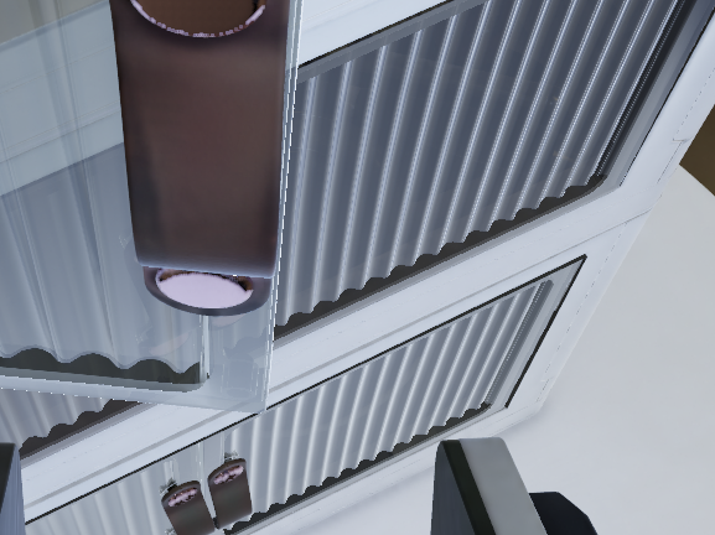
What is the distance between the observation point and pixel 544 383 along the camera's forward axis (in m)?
0.855

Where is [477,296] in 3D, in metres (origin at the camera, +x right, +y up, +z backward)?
(0.052, -0.013, -0.651)

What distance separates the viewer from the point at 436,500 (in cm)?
15.4

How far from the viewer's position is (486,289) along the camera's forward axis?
650 mm

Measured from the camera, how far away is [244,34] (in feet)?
0.547

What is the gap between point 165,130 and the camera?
17.5 centimetres

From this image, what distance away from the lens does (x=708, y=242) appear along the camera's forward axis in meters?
0.977

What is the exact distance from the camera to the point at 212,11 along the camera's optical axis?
0.527ft

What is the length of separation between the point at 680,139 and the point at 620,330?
1.143 feet

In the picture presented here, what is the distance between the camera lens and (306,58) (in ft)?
1.291

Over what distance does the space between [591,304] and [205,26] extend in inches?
24.11

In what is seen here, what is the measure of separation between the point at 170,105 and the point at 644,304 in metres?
0.808

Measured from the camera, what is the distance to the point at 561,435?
91.0 centimetres

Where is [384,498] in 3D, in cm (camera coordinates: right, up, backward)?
(1.7, -14.0, -88.3)

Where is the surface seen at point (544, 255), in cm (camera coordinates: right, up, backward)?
(8.1, 0.5, -65.2)
